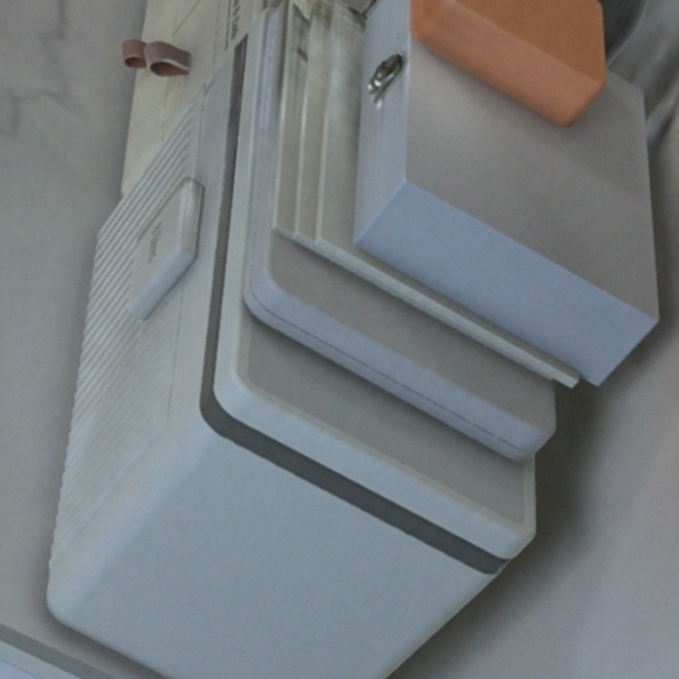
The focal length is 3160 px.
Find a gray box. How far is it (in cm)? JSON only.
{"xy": [533, 259], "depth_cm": 144.1}
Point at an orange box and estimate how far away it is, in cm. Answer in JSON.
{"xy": [523, 27], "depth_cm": 151.7}
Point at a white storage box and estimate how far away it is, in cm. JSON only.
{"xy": [299, 599], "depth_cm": 145.4}
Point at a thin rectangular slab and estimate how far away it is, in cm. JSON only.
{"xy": [338, 178], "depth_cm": 147.8}
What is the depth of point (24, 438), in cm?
157.3
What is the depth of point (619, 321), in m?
1.458
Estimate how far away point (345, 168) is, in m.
1.487
